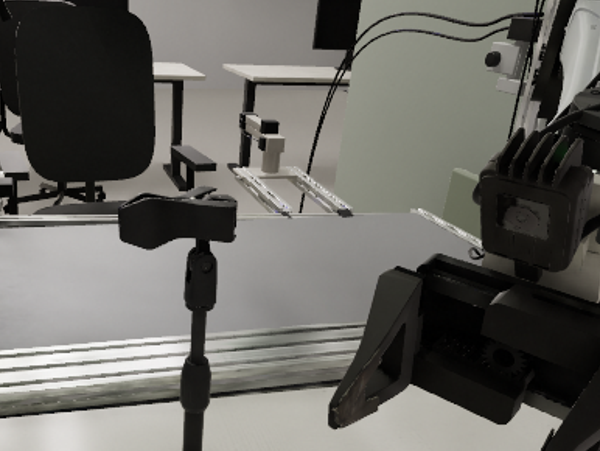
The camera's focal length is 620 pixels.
* **camera proximity the point at (505,411) vs the point at (52,405):** The point at (505,411)
* **depth at the point at (426,433):** 26.5 inches
* **point-to-point distance the point at (327,251)–the point at (294,414):** 19.5 inches
* **distance the point at (505,411) to the point at (153,258):** 31.0 inches
* **the point at (294,414) depth estimate:** 26.4 inches
